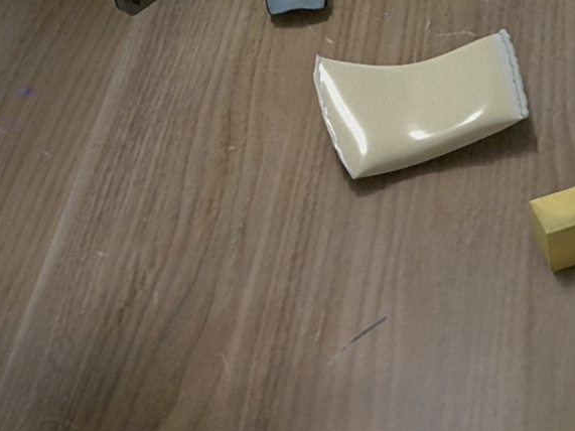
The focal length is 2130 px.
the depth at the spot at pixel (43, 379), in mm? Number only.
997
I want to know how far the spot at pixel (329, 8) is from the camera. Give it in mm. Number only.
1171
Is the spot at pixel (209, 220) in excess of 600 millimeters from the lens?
Yep.
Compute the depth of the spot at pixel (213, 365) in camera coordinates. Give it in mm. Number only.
986
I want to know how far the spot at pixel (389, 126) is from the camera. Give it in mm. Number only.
1061
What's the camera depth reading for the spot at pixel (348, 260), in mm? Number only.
1022
